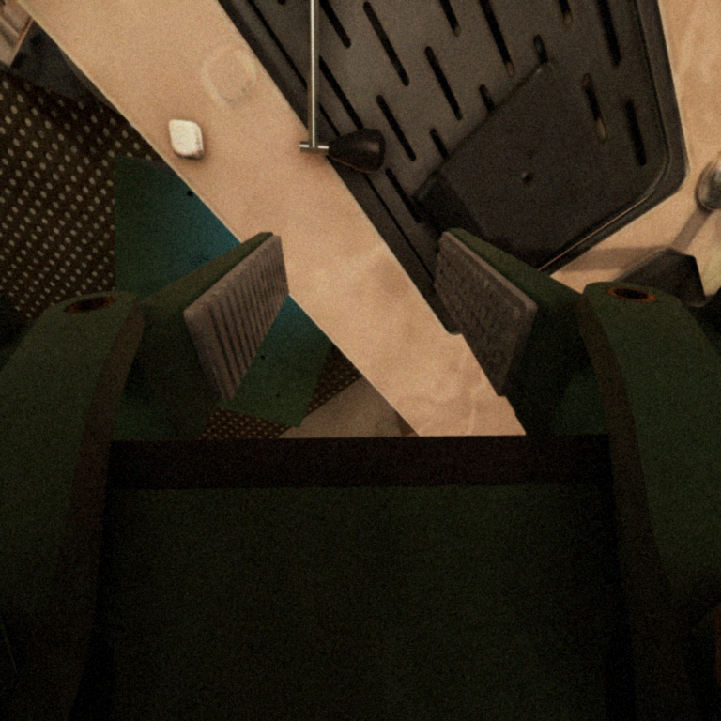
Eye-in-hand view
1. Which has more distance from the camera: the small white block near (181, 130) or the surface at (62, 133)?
surface at (62, 133)
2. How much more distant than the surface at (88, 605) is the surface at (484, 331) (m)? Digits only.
0.056
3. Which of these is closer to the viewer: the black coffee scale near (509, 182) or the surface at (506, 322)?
surface at (506, 322)
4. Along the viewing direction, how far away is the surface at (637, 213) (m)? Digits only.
0.226
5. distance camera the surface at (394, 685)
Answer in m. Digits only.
0.015
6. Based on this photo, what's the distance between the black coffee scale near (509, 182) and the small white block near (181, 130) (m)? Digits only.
0.208
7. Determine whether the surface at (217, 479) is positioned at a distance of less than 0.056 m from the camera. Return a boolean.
True
